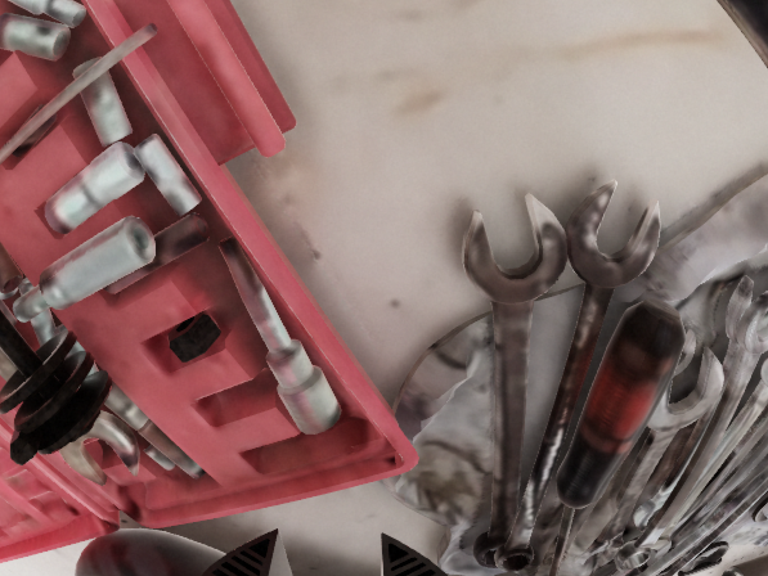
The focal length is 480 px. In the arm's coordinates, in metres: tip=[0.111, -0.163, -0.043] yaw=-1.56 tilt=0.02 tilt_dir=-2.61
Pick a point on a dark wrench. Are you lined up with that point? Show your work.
Dark wrench: pixel (584, 262)
Going straight down, the gripper lands at: (341, 429)
Error right in the picture ~ 0.068 m
Error up in the picture ~ 0.058 m
Picture right, in the arm's axes = (cos(yaw), sin(yaw)) = (cos(-1.56), sin(-1.56)) = (0.011, -1.000)
Picture up, in the arm's axes = (-sin(yaw), cos(yaw)) = (1.000, 0.011)
Move = error right * picture right + error up * picture up = 0.068 * (0.011, -1.000) + 0.058 * (1.000, 0.011) = (0.059, -0.067) m
New position = tip + move = (0.111, -0.163) + (0.059, -0.067) = (0.170, -0.230) m
Length of the move = sqrt(0.059**2 + (-0.067)**2) = 0.089 m
Lined up (within 0.02 m)? 0.089 >= 0.02, so no
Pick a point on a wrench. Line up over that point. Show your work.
Wrench: pixel (751, 319)
Going straight down, the gripper lands at: (341, 429)
Error right in the picture ~ 0.133 m
Error up in the picture ~ 0.044 m
Picture right, in the arm's axes = (cos(yaw), sin(yaw)) = (cos(-1.56), sin(-1.56)) = (0.011, -1.000)
Picture up, in the arm's axes = (-sin(yaw), cos(yaw)) = (1.000, 0.011)
Move = error right * picture right + error up * picture up = 0.133 * (0.011, -1.000) + 0.044 * (1.000, 0.011) = (0.045, -0.133) m
New position = tip + move = (0.111, -0.163) + (0.045, -0.133) = (0.156, -0.296) m
Length of the move = sqrt(0.045**2 + (-0.133)**2) = 0.140 m
Lined up before the move (within 0.02 m)? 0.140 >= 0.02, so no
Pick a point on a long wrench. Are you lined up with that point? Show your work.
Long wrench: pixel (528, 280)
Going straight down, the gripper lands at: (341, 429)
Error right in the picture ~ 0.053 m
Error up in the picture ~ 0.051 m
Picture right, in the arm's axes = (cos(yaw), sin(yaw)) = (cos(-1.56), sin(-1.56)) = (0.011, -1.000)
Picture up, in the arm's axes = (-sin(yaw), cos(yaw)) = (1.000, 0.011)
Move = error right * picture right + error up * picture up = 0.053 * (0.011, -1.000) + 0.051 * (1.000, 0.011) = (0.052, -0.052) m
New position = tip + move = (0.111, -0.163) + (0.052, -0.052) = (0.163, -0.215) m
Length of the move = sqrt(0.052**2 + (-0.052)**2) = 0.074 m
Lined up (within 0.02 m)? 0.074 >= 0.02, so no
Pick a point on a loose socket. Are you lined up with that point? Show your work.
Loose socket: pixel (25, 32)
Going straight down, the gripper lands at: (341, 429)
Error right in the picture ~ -0.069 m
Error up in the picture ~ 0.126 m
Picture right, in the arm's axes = (cos(yaw), sin(yaw)) = (cos(-1.56), sin(-1.56)) = (0.011, -1.000)
Picture up, in the arm's axes = (-sin(yaw), cos(yaw)) = (1.000, 0.011)
Move = error right * picture right + error up * picture up = -0.069 * (0.011, -1.000) + 0.126 * (1.000, 0.011) = (0.125, 0.070) m
New position = tip + move = (0.111, -0.163) + (0.125, 0.070) = (0.236, -0.093) m
Length of the move = sqrt(0.125**2 + 0.070**2) = 0.143 m
Lined up (within 0.02 m)? 0.143 >= 0.02, so no
